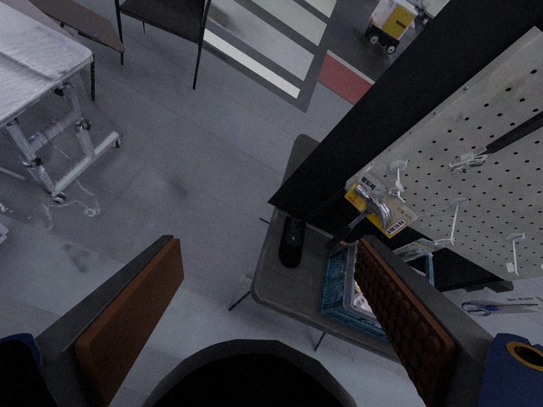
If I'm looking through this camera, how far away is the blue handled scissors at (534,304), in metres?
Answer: 0.610
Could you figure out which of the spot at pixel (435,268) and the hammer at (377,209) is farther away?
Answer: spot at pixel (435,268)
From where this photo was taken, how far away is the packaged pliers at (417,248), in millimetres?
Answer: 564
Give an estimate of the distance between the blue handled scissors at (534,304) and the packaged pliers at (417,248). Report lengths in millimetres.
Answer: 366
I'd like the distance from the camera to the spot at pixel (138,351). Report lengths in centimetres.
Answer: 7.0
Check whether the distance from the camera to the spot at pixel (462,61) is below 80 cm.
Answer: yes
